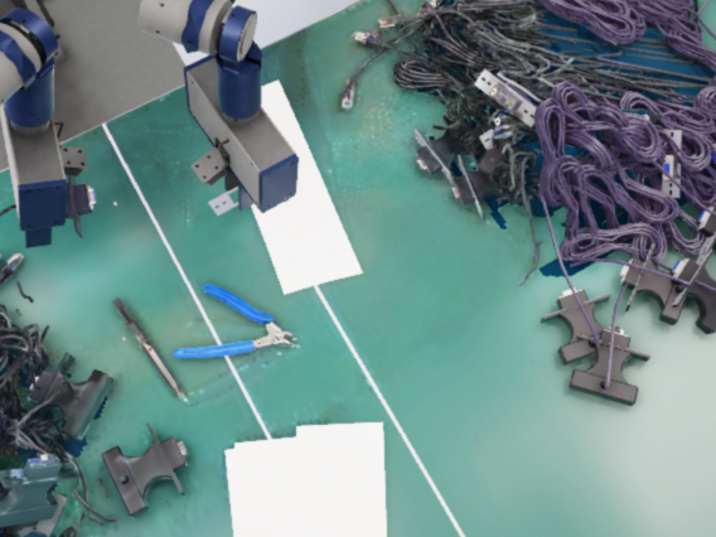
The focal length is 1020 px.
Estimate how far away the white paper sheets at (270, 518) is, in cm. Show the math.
Physical size: about 9.7 cm
Edge pixels: (231, 524), (322, 512)
Apparent size = sqrt((322 - 231)^2 + (524 - 512)^2) = 92 px
Depth = focal length * physical size / apparent size = 1020 * 9.7 / 92 = 107.5 cm
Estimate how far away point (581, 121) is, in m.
1.165
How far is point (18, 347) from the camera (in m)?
1.135
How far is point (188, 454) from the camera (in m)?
1.108
